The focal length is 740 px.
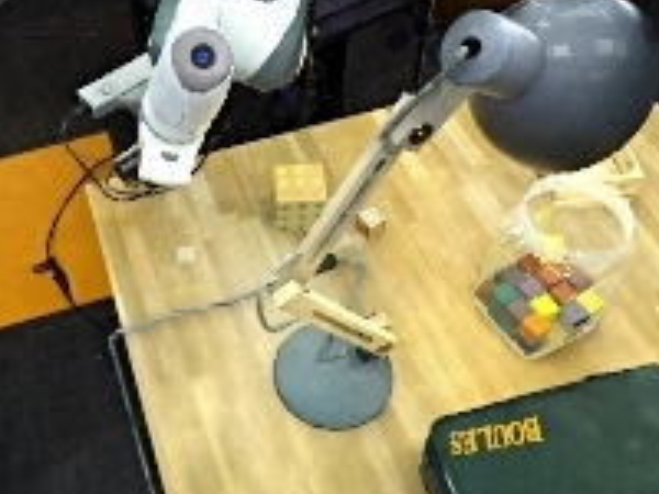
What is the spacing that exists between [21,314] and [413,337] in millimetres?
1185

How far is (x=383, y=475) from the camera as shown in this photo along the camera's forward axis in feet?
2.85

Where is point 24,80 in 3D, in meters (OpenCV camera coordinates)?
(-1.002, -0.548, 2.306)

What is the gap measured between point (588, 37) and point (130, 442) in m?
1.33

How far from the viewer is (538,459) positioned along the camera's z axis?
813mm

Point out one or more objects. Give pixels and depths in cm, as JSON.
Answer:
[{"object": "desk lamp", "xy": [528, 77], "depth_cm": 57.7}, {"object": "clear jar", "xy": [542, 311], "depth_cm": 90.2}, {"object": "light wood cube", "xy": [294, 205], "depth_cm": 102.8}]

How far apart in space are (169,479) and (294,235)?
15.43 inches

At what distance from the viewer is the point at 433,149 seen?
1194mm

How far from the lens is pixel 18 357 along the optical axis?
5.584 feet

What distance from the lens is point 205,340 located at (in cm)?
95.6

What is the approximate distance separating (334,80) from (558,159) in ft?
3.06

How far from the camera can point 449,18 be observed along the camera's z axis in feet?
8.32

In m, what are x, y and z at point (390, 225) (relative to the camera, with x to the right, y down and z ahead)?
(0.080, -0.031, 1.096)

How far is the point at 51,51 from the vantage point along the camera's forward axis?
7.881ft

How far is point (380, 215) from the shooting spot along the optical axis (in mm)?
1066
